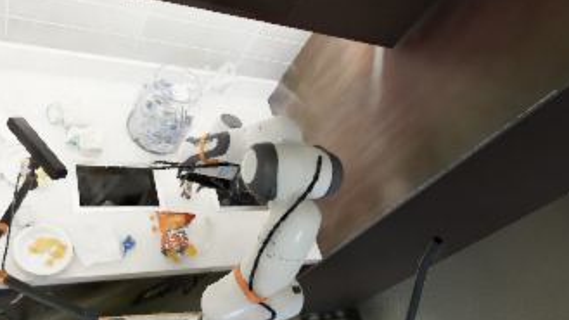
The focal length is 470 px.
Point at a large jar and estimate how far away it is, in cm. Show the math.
Position in the image: (154, 116)
Edge pixels: (144, 150), (186, 67)
Apparent size = √((186 - 144)² + (150 - 67)²) = 93 px
Real size ≈ 30.4 cm
Depth = focal length × real size / apparent size = 470 × 30.4 / 93 = 153.6 cm
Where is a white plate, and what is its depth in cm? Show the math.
Position in the image: (21, 244)
Edge pixels: (42, 223), (42, 275)
Apparent size = 275 - 223 = 52 px
Real size ≈ 14.9 cm
Depth = focal length × real size / apparent size = 470 × 14.9 / 52 = 134.7 cm
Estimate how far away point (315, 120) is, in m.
1.750
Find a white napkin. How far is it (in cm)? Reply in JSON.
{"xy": [85, 239], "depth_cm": 137.5}
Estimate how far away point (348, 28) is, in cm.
130.0
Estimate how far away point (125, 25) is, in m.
1.532
